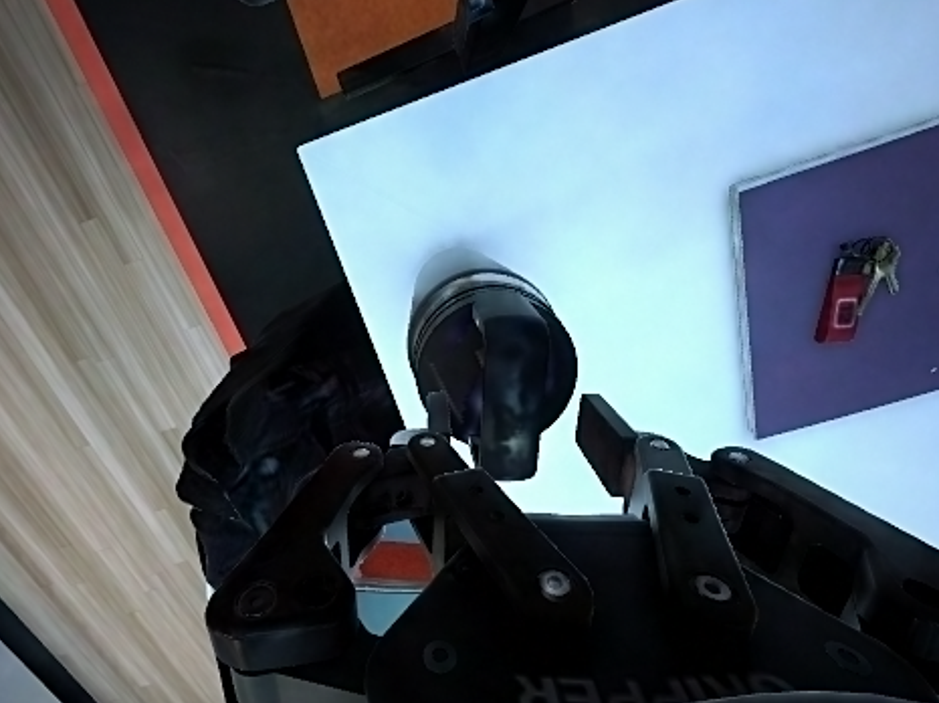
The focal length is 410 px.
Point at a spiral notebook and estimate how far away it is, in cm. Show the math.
Pixel: (780, 251)
Opposite edges: (835, 151), (855, 413)
Span in the image = sqrt((855 - 835)^2 + (413 - 151)^2) = 263 px
Actual span: about 27.0 cm
Depth = focal length * actual span / span in the image = 410 * 27.0 / 263 = 42.1 cm
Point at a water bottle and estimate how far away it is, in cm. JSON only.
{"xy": [439, 289], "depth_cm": 21.6}
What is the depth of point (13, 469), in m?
1.340
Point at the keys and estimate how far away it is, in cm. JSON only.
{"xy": [841, 297], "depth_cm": 39.4}
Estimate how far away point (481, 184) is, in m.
0.381
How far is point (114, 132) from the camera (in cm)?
100.3
